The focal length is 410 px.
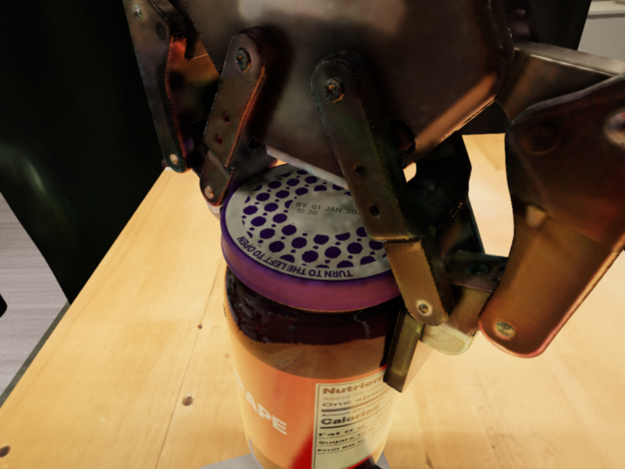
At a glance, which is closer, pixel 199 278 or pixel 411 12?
pixel 411 12

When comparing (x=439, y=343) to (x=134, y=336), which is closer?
(x=439, y=343)

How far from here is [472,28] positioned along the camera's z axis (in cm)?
6.6

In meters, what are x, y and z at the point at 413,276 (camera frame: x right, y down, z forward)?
(0.024, 0.010, 0.098)

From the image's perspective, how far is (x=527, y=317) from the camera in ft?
0.271

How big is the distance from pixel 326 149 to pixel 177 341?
32.6 cm

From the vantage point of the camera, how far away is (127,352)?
367mm

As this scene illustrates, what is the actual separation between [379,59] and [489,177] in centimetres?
58.2

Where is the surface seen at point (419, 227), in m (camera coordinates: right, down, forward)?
(0.024, -0.002, 0.090)

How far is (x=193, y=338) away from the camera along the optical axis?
37.8cm

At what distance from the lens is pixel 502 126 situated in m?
0.807

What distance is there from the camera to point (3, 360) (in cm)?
145.6

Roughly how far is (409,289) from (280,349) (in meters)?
0.042

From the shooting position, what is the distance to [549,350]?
1.144 ft

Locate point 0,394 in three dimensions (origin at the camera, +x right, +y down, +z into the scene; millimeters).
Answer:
(-1025, 527, 1341)

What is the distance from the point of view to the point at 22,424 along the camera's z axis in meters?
0.315

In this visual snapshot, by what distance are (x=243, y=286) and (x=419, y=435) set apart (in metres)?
0.235

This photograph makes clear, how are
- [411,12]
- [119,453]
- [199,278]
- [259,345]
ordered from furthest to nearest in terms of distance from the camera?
[199,278] → [119,453] → [259,345] → [411,12]

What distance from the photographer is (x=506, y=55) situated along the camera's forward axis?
0.219ft

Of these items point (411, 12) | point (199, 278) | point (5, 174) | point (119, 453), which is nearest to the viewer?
point (411, 12)

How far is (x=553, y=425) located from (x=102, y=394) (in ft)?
1.146

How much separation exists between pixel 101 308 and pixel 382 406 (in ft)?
1.189

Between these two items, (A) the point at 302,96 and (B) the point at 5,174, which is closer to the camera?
(A) the point at 302,96
